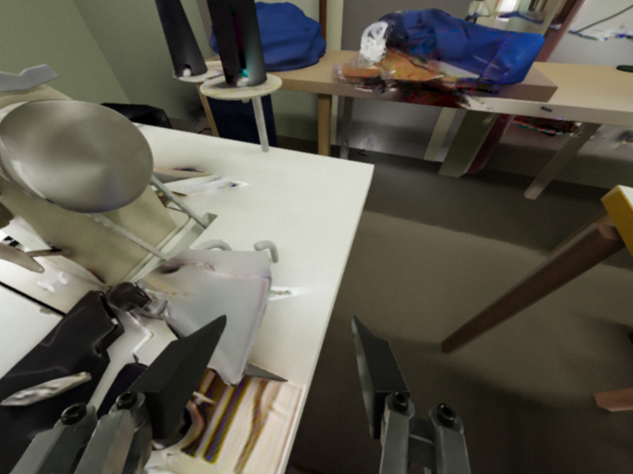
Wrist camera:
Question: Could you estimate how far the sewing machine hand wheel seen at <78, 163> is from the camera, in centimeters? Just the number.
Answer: 14.5

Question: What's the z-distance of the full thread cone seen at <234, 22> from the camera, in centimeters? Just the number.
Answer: 23.3

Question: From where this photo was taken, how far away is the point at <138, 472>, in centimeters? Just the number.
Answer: 7.9

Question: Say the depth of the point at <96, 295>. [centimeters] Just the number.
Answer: 26.6

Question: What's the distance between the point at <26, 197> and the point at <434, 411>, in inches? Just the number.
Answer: 12.2

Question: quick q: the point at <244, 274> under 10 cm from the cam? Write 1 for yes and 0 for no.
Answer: 0

